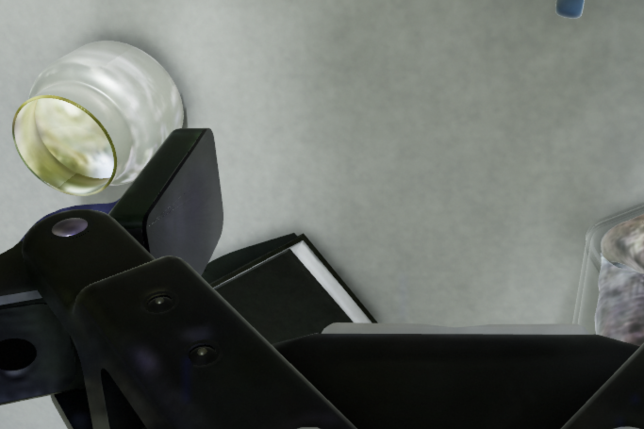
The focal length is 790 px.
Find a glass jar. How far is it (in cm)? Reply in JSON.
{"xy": [78, 114], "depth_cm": 42.1}
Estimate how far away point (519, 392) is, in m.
0.077
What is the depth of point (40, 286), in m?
0.095
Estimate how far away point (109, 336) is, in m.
0.075
